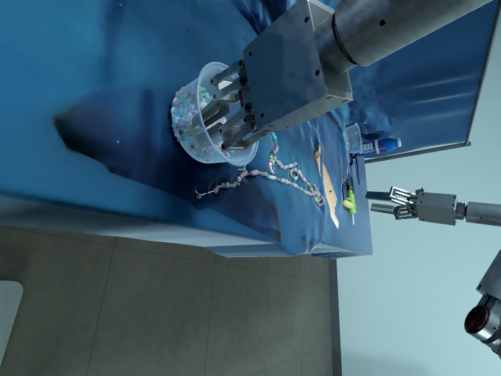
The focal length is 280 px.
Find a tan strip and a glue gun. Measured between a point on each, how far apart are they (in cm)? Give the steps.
Tan strip: pixel (333, 200), depth ≈ 98.2 cm
Glue gun: pixel (348, 202), depth ≈ 107.7 cm
Offset across the image ≈ 8.4 cm
Depth offset = 107.7 − 98.2 = 9.5 cm
Distance = √(offset across the image² + depth offset²) = √(8.4² + 9.5²) = 12.7 cm
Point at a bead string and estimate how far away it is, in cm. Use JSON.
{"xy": [271, 163], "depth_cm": 61.1}
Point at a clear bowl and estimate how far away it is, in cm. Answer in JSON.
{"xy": [196, 130], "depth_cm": 34.6}
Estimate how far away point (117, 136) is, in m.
0.301
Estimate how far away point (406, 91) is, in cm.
107.2
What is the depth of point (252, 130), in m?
0.285
